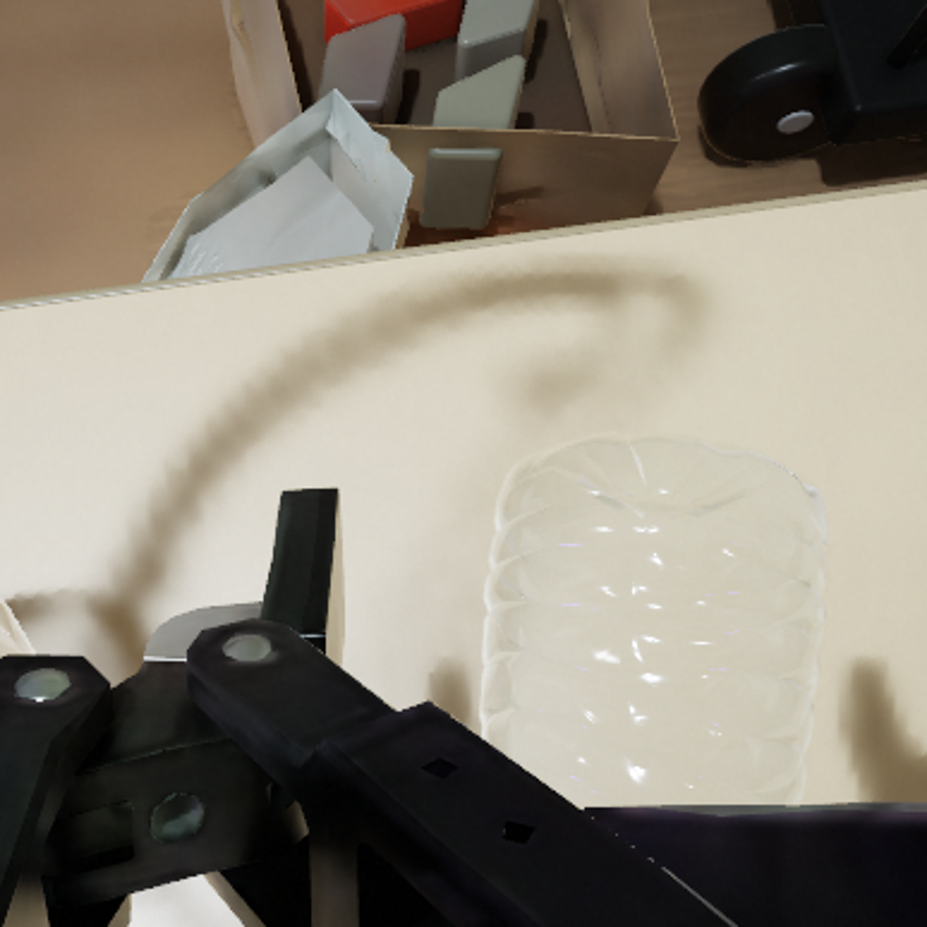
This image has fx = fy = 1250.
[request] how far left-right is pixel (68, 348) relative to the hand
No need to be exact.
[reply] 4 inches to the left.
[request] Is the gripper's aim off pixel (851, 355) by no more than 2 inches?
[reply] No.
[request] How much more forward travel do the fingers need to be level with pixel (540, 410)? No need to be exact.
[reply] 5 inches.
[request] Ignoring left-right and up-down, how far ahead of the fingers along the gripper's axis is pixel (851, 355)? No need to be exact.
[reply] 5 inches.
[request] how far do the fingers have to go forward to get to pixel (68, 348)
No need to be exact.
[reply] 5 inches.
